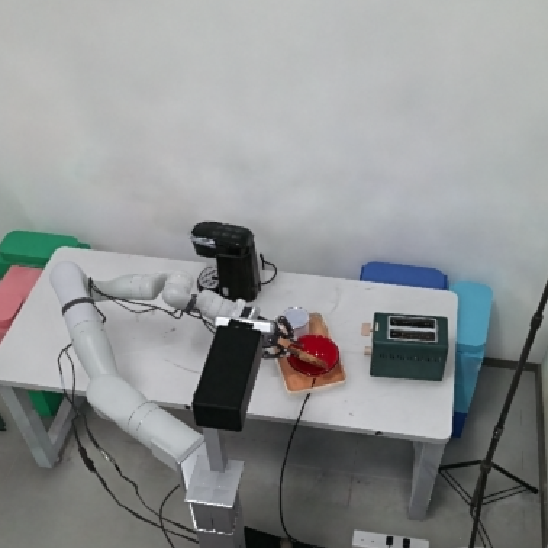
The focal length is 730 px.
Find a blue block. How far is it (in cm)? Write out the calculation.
Location: (434, 280)
Edge pixels: (361, 270), (446, 280)
Span in pixels = sqrt((446 - 361)^2 + (280 - 270)^2) = 86 px
Real span ≈ 29.6 cm
Distance = focal length * real span / span in pixels = 730 * 29.6 / 86 = 251.3 cm
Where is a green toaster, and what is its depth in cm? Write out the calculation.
Location: (402, 354)
Edge pixels: (371, 344), (447, 349)
Span in pixels = sqrt((447 - 371)^2 + (349 - 344)^2) = 76 px
Real span ≈ 21.7 cm
Distance = focal length * real span / span in pixels = 730 * 21.7 / 76 = 208.4 cm
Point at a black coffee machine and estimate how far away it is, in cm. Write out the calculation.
Location: (242, 252)
Edge pixels: (217, 222), (255, 298)
Span in pixels = sqrt((255 - 217)^2 + (298 - 222)^2) = 85 px
Real span ≈ 27.9 cm
Distance = focal length * real span / span in pixels = 730 * 27.9 / 85 = 239.6 cm
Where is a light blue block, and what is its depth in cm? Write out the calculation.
Location: (467, 341)
Edge pixels: (471, 283), (471, 387)
Span in pixels = 387 - 283 = 104 px
Real span ≈ 35.8 cm
Distance = focal length * real span / span in pixels = 730 * 35.8 / 104 = 251.3 cm
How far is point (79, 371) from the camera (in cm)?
222.1
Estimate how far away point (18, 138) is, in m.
2.461
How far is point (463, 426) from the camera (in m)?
2.659
